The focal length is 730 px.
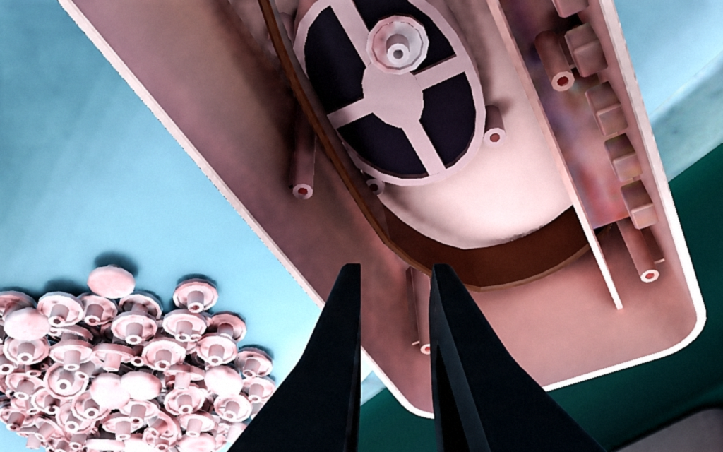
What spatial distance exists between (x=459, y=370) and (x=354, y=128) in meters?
0.112

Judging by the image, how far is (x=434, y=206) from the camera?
0.780 ft

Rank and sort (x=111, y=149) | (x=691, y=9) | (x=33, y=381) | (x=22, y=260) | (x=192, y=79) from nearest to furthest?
(x=192, y=79), (x=691, y=9), (x=111, y=149), (x=22, y=260), (x=33, y=381)

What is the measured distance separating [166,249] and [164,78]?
0.115 metres

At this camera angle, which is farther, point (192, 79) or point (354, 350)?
point (192, 79)

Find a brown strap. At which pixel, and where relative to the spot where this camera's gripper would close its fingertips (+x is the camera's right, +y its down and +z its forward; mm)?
[524, 262], offset (47, 1, 98)

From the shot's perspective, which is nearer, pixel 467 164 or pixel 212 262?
pixel 467 164

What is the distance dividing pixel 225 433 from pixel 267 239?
0.185 metres

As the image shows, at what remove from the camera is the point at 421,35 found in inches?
7.19

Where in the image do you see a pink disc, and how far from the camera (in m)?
[253,364], 0.288 m

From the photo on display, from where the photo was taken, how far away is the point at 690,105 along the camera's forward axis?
221mm

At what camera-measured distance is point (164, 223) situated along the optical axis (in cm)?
24.5

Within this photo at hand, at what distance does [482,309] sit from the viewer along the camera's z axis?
0.238m

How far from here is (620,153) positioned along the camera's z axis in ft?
0.576

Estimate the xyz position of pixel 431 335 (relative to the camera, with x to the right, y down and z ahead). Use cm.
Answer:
(1.3, 2.1, 13.9)

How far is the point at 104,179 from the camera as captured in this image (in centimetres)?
23.2

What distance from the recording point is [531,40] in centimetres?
17.7

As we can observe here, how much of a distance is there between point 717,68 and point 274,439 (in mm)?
184

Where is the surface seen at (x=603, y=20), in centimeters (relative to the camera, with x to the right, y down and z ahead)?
(4.5, -3.8, 13.5)
